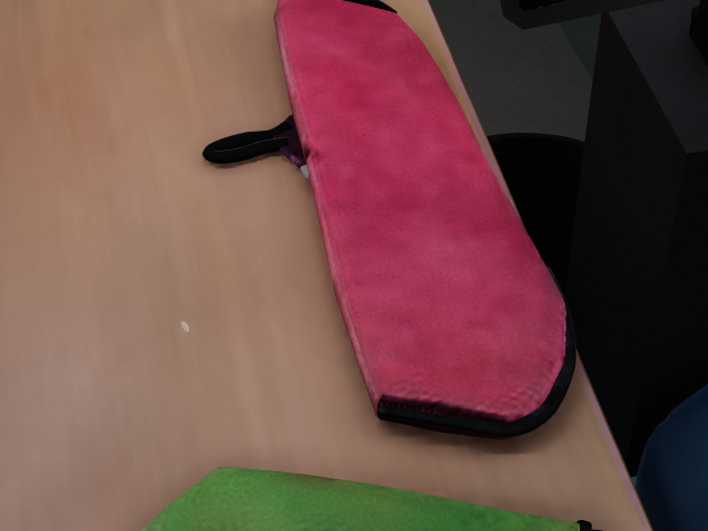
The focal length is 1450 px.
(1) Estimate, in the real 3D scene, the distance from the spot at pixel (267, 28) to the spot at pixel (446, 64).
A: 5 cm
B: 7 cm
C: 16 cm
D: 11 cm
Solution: D
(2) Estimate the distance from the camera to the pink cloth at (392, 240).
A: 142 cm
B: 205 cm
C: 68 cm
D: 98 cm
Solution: C
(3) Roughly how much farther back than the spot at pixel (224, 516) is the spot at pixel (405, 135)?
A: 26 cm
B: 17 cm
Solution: B
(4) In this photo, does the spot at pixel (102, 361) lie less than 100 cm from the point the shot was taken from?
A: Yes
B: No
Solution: A
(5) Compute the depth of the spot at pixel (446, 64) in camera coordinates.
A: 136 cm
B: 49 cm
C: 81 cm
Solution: C
